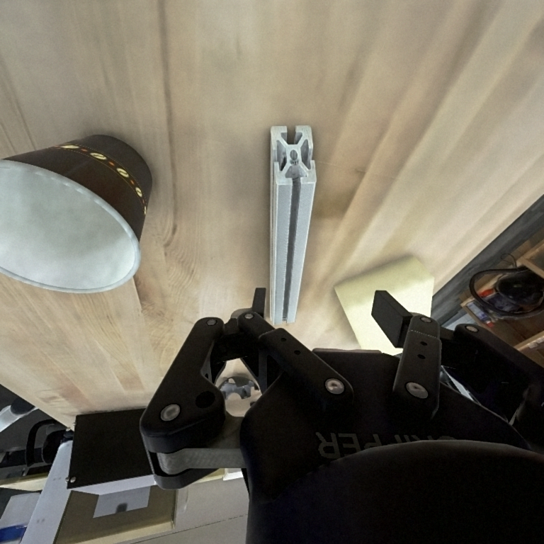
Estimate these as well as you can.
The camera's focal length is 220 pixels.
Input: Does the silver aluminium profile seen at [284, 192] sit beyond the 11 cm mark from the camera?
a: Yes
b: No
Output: a: Yes
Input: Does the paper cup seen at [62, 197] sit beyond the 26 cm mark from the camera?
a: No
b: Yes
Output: a: No
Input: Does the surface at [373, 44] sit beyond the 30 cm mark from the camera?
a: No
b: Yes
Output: a: No
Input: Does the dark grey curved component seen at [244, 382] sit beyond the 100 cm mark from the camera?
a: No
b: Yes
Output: a: No
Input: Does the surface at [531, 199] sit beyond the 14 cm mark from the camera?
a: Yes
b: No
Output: a: Yes
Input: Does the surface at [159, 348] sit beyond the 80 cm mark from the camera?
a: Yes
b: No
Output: b: No
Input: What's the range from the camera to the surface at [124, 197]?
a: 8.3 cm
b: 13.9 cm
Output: b: 13.9 cm
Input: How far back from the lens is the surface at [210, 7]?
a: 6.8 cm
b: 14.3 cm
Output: b: 14.3 cm
